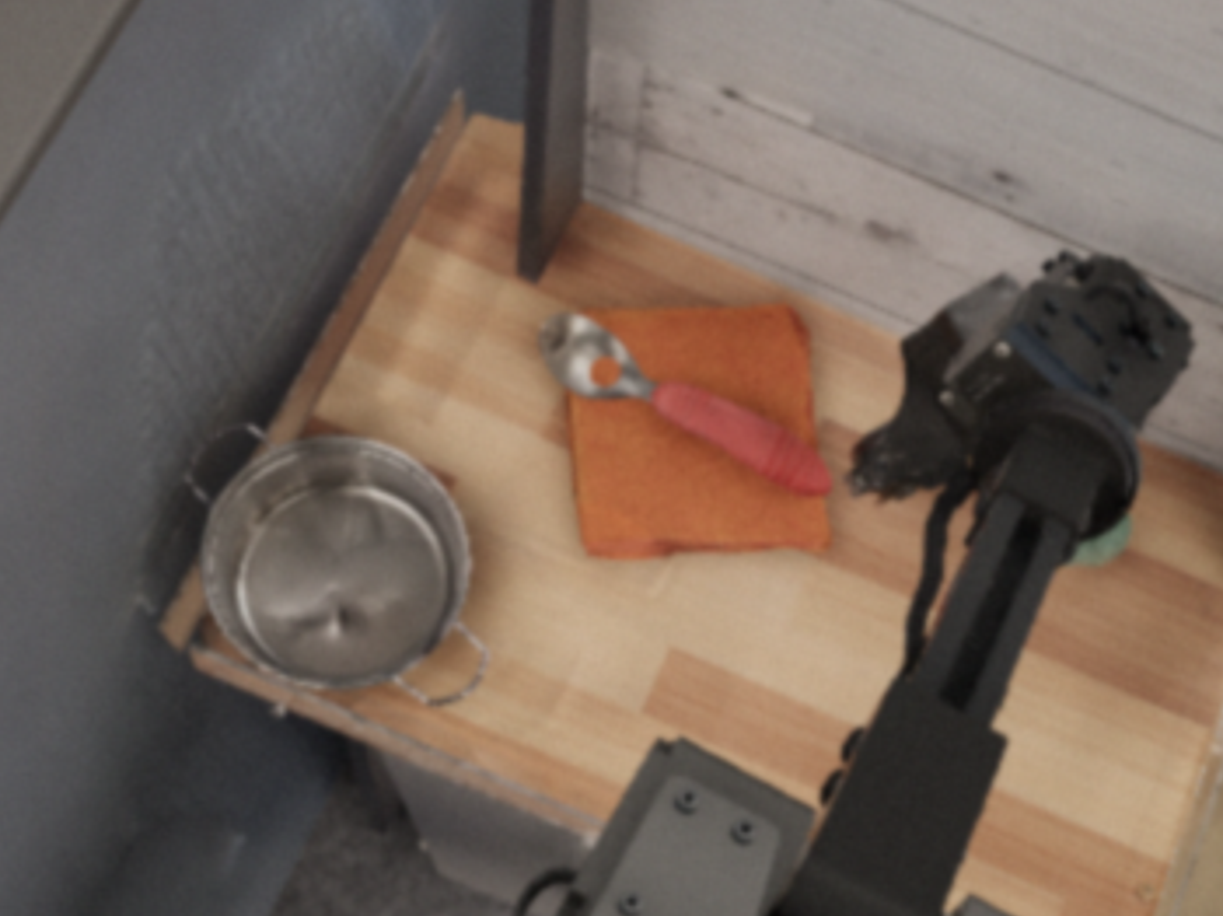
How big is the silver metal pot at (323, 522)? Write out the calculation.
Actual span ~ 10.2 cm
Opposite edges: (199, 549), (467, 578)
Apparent span = sqrt((467 - 199)**2 + (578 - 549)**2) = 270 px
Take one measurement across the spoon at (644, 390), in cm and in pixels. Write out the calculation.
Actual span ~ 13.7 cm
Opposite edges: (538, 332), (827, 492)
Apparent span = sqrt((827 - 538)**2 + (492 - 332)**2) = 330 px
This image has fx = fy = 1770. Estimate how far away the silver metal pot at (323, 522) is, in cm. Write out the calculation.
Distance from the camera = focal length * actual span / apparent span = 1770 * 10.2 / 270 = 66.9 cm
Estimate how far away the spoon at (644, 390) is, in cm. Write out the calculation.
Distance from the camera = focal length * actual span / apparent span = 1770 * 13.7 / 330 = 73.5 cm
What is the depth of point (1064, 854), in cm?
71.8
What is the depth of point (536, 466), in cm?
73.9
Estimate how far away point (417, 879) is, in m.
1.279
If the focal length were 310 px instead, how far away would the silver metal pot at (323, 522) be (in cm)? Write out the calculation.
Distance from the camera = focal length * actual span / apparent span = 310 * 10.2 / 270 = 11.7 cm
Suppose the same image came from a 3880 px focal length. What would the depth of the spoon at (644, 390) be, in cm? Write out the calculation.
Distance from the camera = focal length * actual span / apparent span = 3880 * 13.7 / 330 = 161.1 cm
